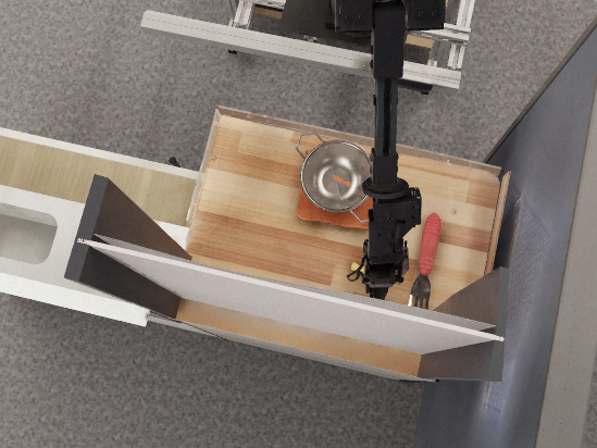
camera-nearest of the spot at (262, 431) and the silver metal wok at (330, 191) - The silver metal wok at (330, 191).
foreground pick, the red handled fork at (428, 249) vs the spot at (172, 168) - The red handled fork at (428, 249).
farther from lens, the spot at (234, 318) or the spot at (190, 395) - The spot at (190, 395).
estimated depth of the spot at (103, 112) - 5 ft.
